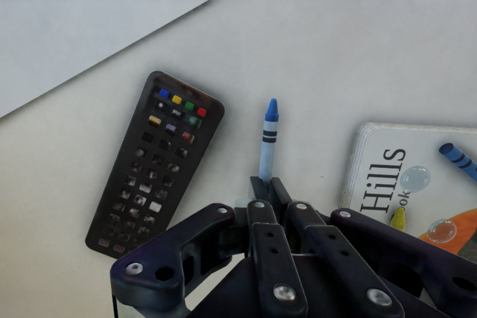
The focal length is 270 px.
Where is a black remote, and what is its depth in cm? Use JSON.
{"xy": [152, 162], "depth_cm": 16.9}
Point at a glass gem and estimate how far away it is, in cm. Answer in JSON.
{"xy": [408, 183], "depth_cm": 16.7}
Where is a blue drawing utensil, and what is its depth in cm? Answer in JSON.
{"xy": [467, 168], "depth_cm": 16.3}
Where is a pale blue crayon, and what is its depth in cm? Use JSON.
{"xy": [269, 152], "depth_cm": 15.5}
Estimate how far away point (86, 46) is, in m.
0.161
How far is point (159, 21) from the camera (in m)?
0.156
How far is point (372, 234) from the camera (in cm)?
10.9
